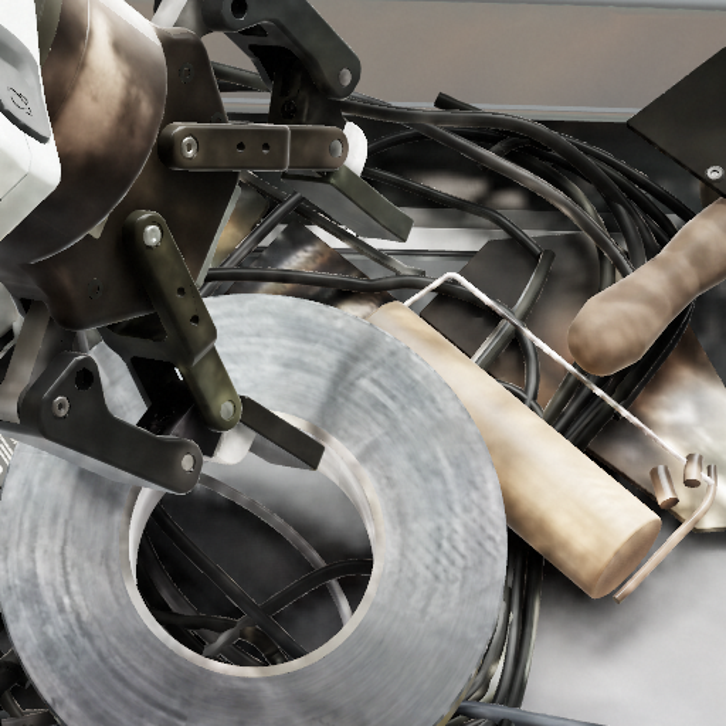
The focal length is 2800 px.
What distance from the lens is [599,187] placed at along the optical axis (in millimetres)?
970

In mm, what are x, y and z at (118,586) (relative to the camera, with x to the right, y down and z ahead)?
(-73, 67, 839)

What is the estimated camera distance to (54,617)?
2.745 feet

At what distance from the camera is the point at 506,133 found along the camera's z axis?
97.6cm

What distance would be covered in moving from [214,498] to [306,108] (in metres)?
0.211

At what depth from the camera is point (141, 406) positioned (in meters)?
0.851

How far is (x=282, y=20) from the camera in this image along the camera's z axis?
73.2cm

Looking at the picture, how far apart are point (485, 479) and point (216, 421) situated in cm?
14.1

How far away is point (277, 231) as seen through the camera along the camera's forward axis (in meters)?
0.985

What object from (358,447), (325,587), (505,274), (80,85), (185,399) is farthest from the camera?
(505,274)

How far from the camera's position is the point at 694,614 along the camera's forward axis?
906 mm

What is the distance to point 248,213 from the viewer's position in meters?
0.977

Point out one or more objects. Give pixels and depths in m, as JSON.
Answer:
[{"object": "tangled black cables", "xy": [540, 177], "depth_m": 0.978}]

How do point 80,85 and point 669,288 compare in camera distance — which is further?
point 669,288

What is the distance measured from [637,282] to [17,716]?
0.242m

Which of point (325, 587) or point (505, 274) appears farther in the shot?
point (505, 274)

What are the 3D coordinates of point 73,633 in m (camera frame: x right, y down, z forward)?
(-0.087, 0.081, 0.836)

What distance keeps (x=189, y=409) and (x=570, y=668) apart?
21.6 centimetres
